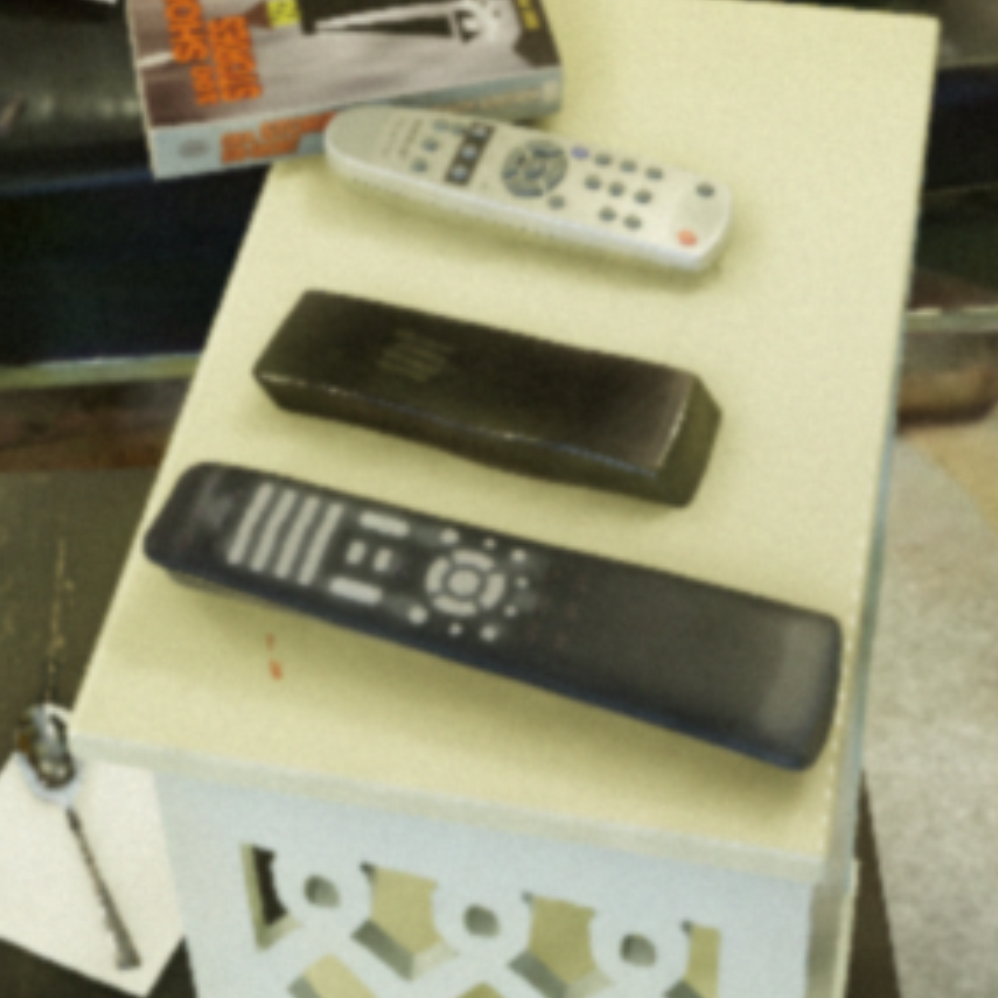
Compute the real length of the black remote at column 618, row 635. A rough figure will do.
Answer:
Roughly 24 centimetres at its longest.
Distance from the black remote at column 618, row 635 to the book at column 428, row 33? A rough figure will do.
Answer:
Roughly 31 centimetres.
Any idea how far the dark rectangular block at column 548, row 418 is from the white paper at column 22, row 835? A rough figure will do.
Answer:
Somewhere around 89 centimetres.
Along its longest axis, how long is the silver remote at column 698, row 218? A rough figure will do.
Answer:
About 17 centimetres, I think.
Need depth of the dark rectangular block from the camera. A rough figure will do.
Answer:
The depth is 101 centimetres.
